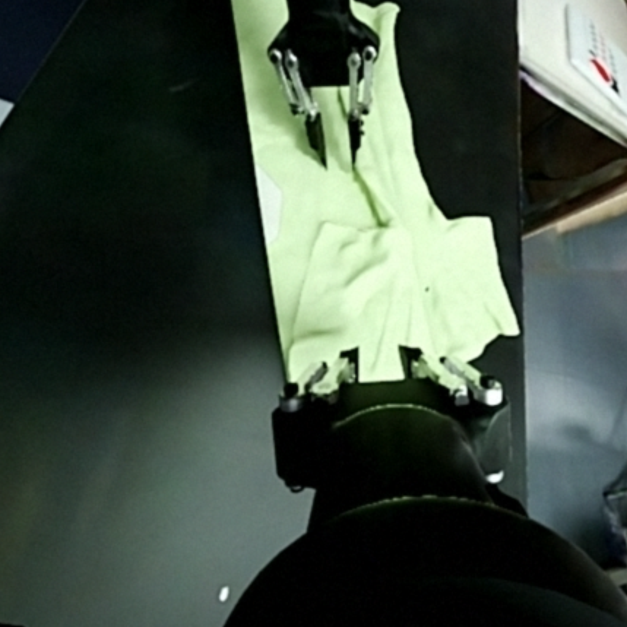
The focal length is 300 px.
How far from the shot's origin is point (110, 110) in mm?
299

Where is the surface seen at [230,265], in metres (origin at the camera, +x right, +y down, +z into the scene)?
(-0.072, -0.051, 0.306)

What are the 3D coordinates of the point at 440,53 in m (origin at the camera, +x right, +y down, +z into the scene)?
(0.214, -0.432, 0.420)

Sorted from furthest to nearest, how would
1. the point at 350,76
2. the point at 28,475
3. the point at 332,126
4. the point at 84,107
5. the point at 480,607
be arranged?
the point at 332,126
the point at 84,107
the point at 28,475
the point at 350,76
the point at 480,607

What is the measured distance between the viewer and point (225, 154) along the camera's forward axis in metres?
0.32

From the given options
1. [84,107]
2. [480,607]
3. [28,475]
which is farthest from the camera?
[84,107]

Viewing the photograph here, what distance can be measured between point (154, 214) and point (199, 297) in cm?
8.6

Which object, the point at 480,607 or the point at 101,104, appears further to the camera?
the point at 101,104

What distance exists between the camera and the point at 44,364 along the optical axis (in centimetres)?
26.9

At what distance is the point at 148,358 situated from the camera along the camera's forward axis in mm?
283

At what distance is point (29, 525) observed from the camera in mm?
258

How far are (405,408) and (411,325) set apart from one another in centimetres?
23.5

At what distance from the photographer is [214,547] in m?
0.28

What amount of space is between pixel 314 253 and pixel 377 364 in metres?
0.13

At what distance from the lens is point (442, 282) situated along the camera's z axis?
356 millimetres

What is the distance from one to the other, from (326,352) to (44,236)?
0.803 ft

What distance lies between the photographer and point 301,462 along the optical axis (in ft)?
0.38

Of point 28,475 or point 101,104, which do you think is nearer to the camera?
point 28,475

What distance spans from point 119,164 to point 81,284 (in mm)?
112

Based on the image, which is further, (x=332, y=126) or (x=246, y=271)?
(x=332, y=126)

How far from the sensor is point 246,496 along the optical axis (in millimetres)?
287

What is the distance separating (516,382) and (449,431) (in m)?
0.37

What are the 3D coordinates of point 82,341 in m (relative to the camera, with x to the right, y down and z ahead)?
(-0.169, 0.015, 0.275)
